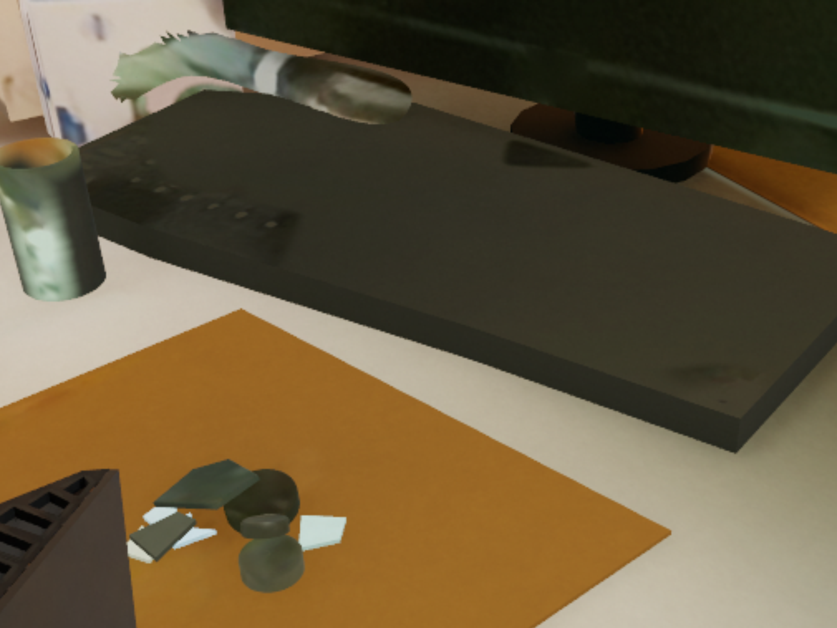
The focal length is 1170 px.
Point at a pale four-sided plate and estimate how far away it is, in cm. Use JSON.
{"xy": [330, 529], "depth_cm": 40.6}
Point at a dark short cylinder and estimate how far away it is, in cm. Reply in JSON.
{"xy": [257, 572], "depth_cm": 37.9}
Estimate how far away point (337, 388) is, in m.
0.482
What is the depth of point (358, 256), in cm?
54.7
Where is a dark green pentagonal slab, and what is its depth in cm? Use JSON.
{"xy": [184, 492], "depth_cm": 41.4}
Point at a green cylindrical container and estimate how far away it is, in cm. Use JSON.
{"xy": [43, 232], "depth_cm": 52.5}
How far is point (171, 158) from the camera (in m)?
0.640
